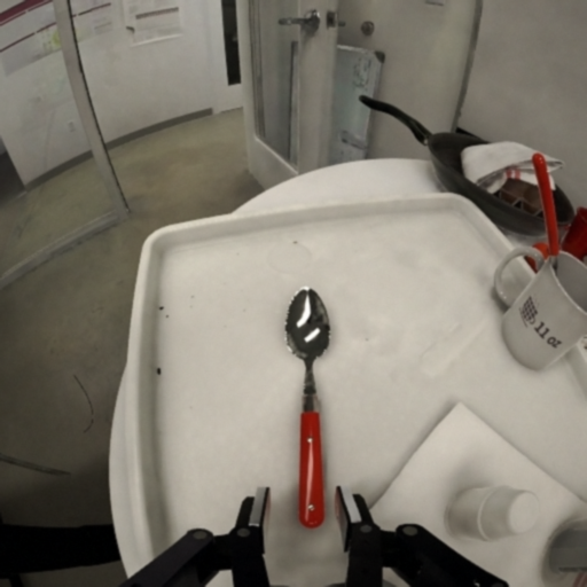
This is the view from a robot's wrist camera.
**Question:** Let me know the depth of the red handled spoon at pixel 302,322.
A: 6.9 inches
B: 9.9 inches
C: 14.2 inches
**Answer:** B

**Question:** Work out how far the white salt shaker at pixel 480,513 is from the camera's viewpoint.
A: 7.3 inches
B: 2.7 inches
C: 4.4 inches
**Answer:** C

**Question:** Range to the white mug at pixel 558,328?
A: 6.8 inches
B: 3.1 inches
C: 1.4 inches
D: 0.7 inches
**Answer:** A

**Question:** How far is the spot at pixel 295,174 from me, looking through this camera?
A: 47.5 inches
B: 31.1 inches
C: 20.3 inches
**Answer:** A

